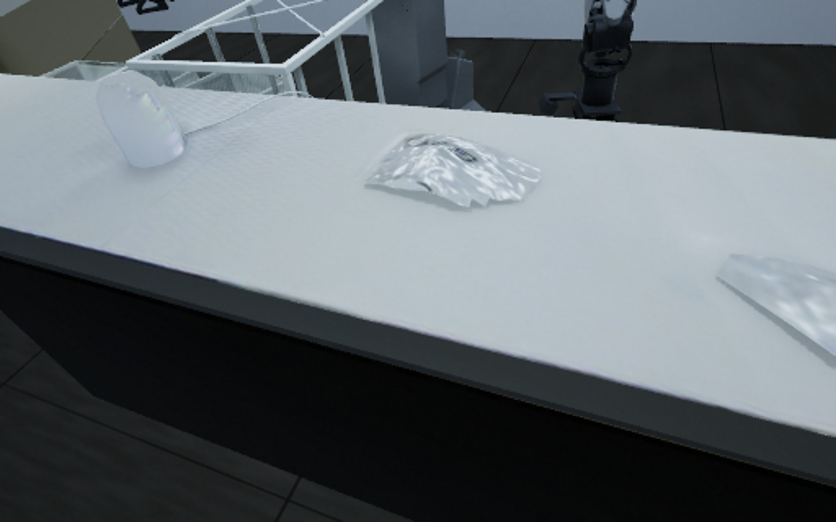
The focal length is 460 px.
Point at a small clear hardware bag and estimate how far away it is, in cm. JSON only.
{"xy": [454, 167], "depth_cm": 40.4}
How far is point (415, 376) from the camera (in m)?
0.686
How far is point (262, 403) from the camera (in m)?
1.005
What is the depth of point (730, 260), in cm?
30.8
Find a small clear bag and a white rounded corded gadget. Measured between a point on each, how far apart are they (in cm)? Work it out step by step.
Small clear bag: pixel (797, 302), depth ≈ 27.1 cm
White rounded corded gadget: pixel (128, 108), depth ≈ 44.6 cm
Gap in the image plane ≈ 53.0 cm
Depth gap = 44.6 − 27.1 = 17.5 cm
Straight-line distance = √(gap in the image plane² + depth gap²) = √(53.0² + 17.5²) = 55.8 cm
